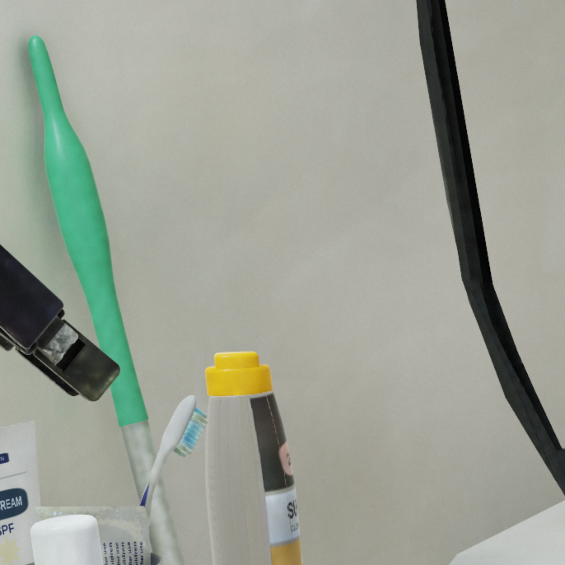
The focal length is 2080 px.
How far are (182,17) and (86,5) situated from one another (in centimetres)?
11.1

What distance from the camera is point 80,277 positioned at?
4.297 feet

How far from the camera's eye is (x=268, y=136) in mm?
1563

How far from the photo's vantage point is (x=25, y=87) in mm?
1323

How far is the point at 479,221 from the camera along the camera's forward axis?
558 mm

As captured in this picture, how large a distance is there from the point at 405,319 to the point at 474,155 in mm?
201

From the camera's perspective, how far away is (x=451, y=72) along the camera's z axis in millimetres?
550

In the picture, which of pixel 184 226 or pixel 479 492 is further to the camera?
pixel 479 492

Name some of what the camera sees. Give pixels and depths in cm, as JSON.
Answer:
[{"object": "bottle", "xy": [273, 553], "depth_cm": 108.9}, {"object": "long handled utensil", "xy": [87, 224], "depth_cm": 130.3}, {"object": "toothbrush", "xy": [180, 434], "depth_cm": 100.9}]

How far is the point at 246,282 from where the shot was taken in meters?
1.526

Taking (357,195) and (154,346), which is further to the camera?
(357,195)

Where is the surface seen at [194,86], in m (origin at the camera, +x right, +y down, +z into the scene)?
(-0.062, -0.140, 1.483)

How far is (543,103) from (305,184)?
1.473 ft

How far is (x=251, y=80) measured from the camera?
154.7cm

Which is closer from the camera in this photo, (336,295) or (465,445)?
(336,295)

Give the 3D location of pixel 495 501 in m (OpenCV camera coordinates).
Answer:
(0.188, 0.194, 1.845)

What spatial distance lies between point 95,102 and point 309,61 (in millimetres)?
281

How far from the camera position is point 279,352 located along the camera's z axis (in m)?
1.559
